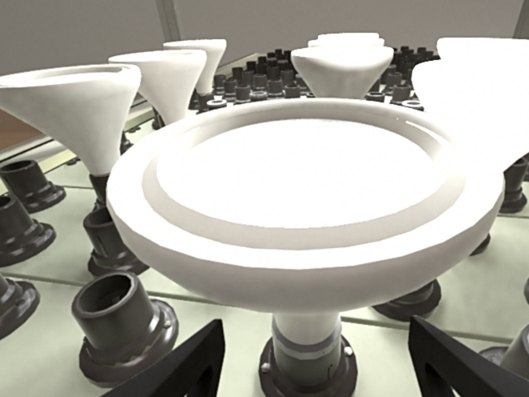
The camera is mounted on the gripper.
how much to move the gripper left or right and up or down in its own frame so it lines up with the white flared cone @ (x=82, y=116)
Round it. 19 cm left; 7 cm up
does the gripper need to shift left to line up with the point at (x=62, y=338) yes
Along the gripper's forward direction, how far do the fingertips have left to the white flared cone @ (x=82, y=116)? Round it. about 16 cm
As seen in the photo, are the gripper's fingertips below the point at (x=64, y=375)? no
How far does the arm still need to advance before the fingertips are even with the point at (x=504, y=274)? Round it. about 12 cm
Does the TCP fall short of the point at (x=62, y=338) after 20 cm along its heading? no
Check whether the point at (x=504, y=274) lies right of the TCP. yes
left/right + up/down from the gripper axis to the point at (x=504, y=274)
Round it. 16 cm right; 5 cm down
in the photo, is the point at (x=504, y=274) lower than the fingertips no
